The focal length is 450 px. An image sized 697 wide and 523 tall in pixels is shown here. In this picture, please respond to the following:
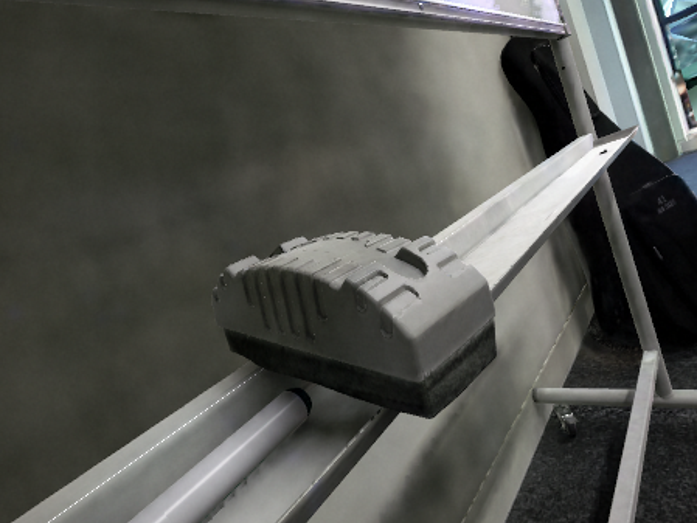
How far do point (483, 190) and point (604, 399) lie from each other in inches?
22.67

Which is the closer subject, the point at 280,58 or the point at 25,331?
the point at 25,331

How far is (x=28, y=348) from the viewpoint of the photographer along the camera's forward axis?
15.87 inches

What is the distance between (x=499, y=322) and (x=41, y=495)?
0.974m

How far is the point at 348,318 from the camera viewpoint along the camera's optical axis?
16.7 centimetres

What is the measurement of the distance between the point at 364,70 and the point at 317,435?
0.828 meters

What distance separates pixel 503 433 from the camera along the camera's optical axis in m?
1.035

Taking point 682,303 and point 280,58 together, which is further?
point 682,303

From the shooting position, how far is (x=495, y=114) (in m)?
1.376

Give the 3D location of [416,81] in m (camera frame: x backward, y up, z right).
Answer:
(-1.042, 0.418, 0.158)

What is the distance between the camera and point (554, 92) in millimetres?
1392

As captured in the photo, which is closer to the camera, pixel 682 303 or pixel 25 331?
pixel 25 331

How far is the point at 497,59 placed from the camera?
4.854 feet

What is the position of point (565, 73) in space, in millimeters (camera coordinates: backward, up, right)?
(-882, 366, 422)

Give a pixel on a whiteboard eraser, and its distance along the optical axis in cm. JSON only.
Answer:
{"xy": [359, 332], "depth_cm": 16.5}

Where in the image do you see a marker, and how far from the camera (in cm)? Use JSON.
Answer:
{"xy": [197, 502], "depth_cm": 16.2}

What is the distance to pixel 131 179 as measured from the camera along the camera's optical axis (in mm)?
501

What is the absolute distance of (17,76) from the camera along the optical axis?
0.434 meters

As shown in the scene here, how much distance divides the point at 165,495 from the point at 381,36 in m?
0.990
